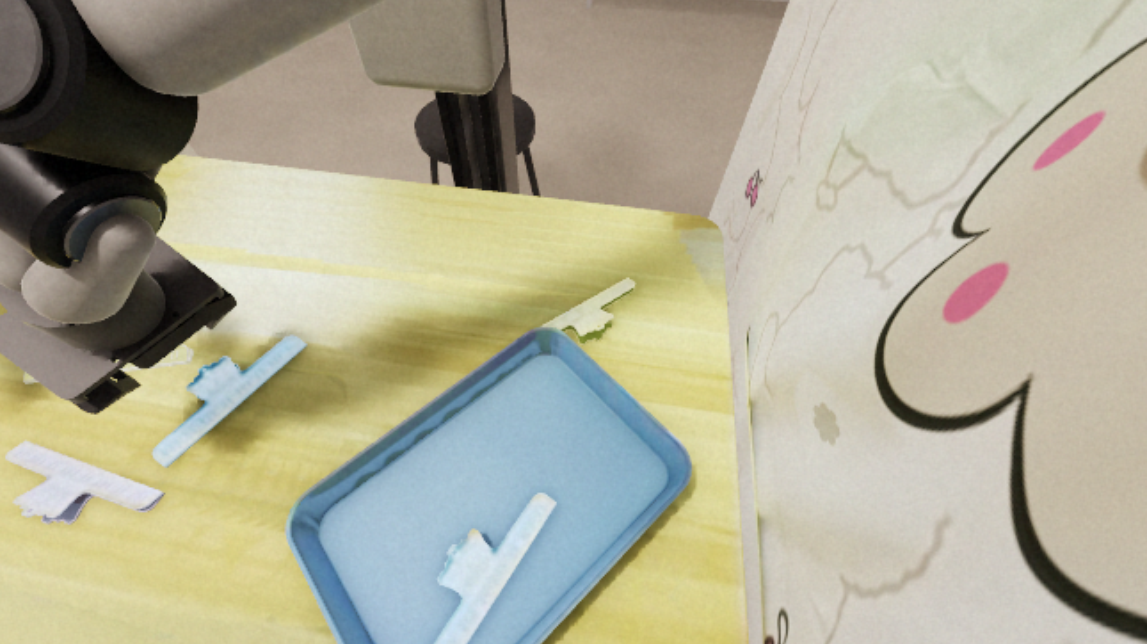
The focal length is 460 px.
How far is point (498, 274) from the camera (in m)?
0.510
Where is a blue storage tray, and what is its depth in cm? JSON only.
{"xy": [550, 415], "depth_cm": 41.1}
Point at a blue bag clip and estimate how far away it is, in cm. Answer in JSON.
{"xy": [221, 388], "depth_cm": 41.6}
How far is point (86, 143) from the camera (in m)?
0.179
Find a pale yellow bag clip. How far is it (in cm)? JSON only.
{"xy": [587, 313], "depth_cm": 46.5}
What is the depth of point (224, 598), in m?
0.331
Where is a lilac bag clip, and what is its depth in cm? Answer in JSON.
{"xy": [72, 493], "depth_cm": 36.1}
